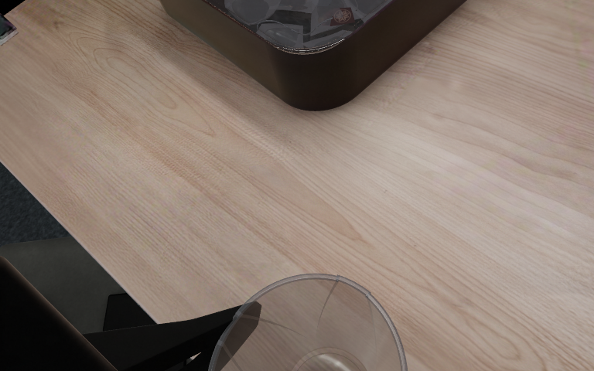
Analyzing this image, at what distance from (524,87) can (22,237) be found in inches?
45.62

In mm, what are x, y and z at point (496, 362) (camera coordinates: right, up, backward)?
(107, -95, -228)

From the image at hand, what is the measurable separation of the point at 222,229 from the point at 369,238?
3.95 inches

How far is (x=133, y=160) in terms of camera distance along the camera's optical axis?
336mm

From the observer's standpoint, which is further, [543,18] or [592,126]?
[543,18]

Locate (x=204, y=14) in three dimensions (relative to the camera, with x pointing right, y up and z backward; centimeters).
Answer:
(-7.3, 13.5, -33.5)

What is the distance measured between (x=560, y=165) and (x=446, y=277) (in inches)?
4.34

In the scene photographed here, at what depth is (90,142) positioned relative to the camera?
0.35m

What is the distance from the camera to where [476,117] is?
0.31 meters

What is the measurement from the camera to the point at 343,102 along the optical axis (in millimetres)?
325

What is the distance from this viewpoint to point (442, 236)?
26.6cm

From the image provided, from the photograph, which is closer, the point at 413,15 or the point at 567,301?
the point at 567,301

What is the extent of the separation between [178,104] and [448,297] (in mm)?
256

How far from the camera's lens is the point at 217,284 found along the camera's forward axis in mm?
274

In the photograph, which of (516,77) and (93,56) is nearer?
(516,77)

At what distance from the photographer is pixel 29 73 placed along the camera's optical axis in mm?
409

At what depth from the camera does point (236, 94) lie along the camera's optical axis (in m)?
0.35
